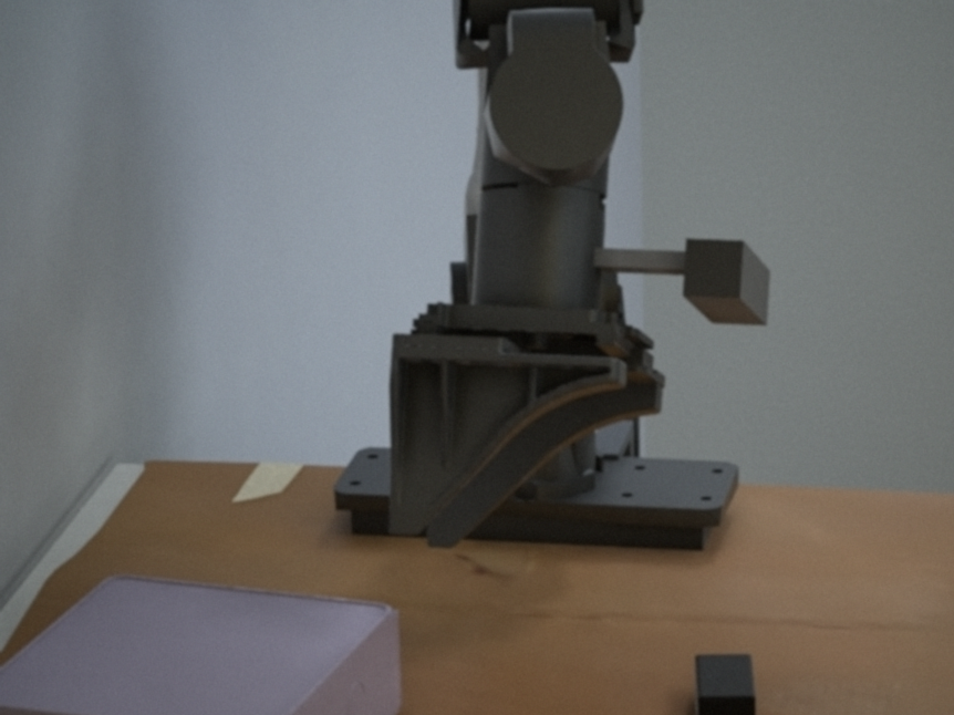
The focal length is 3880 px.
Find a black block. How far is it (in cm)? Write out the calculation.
Position in the image: (723, 683)
Endpoints: (695, 695), (755, 695)
Size in pixels = 755 − 695 = 60 px
Actual size ≈ 2.7 cm
Distance from the camera = focal length × actual size ÷ size in pixels = 3880 × 2.7 ÷ 60 = 174.6 cm
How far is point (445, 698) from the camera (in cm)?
177.0
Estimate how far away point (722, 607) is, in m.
1.868
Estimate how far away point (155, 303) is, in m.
2.167
